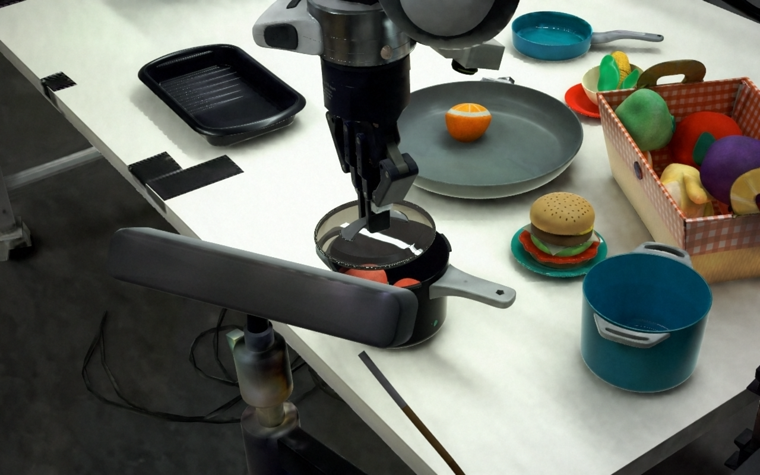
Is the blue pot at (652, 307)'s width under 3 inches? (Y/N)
N
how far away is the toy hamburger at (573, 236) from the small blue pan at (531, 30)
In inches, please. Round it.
23 inches
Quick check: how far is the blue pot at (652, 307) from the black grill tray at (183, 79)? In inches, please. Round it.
30 inches
